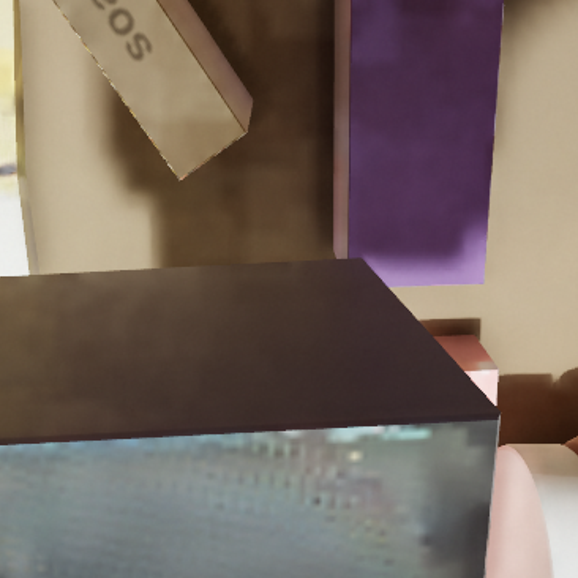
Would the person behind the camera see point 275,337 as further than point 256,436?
Yes

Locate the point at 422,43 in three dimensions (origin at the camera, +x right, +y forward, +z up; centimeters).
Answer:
(3.3, 22.0, 6.1)

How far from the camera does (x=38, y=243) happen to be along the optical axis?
27.8 centimetres

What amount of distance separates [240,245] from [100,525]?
8.60 inches

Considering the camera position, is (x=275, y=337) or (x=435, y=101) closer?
(x=275, y=337)

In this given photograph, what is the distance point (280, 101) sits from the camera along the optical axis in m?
0.269

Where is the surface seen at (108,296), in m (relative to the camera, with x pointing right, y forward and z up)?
(-0.023, 0.101, -0.001)

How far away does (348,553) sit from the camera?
2.73 inches

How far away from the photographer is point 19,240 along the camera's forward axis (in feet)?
0.870

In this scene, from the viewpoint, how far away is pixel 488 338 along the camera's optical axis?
0.964 feet

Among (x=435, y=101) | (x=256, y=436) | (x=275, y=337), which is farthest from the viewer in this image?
(x=435, y=101)

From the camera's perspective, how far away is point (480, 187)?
0.231m

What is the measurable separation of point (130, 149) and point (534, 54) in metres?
0.128

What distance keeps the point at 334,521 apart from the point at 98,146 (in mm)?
223

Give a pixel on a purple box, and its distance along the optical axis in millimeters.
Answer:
(439,22), 219 millimeters

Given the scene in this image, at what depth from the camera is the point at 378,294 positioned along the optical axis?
0.100 metres

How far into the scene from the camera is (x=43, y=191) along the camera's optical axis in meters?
0.274

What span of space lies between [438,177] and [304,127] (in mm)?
59
